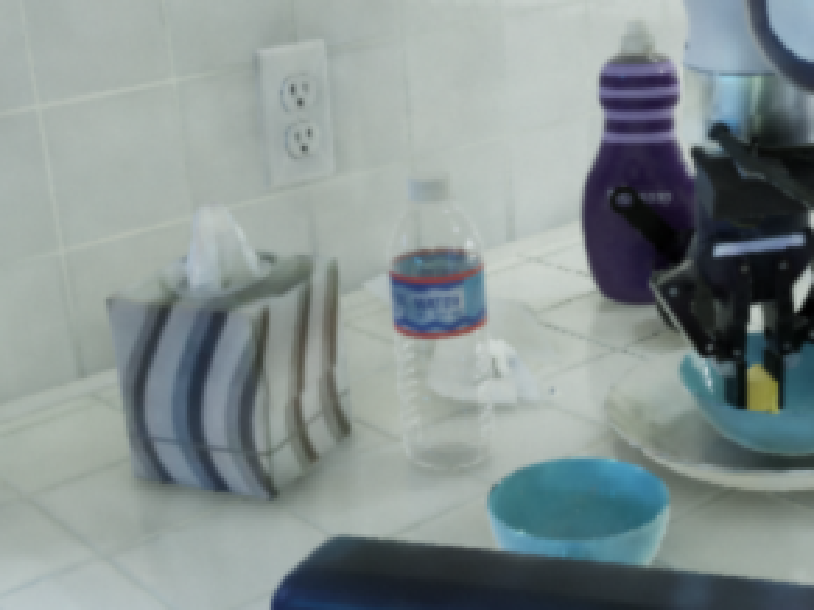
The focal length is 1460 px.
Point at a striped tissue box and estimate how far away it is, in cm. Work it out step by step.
Pixel: (236, 421)
Edges: (214, 202), (243, 495)
Size in pixels = √((243 - 214)² + (495 - 202)²) = 294 px
Real size ≈ 19.2 cm
Depth = focal length · real size / size in pixels = 1460 · 19.2 / 294 = 95.3 cm
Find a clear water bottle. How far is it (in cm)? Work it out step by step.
Pixel: (448, 395)
Edges: (431, 201), (453, 467)
Size in pixels = √((453 - 431)² + (467 - 201)²) = 267 px
Real size ≈ 17.7 cm
Depth = focal length · real size / size in pixels = 1460 · 17.7 / 267 = 96.8 cm
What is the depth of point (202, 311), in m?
0.917
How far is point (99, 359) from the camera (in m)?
1.148
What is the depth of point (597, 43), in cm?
142.6
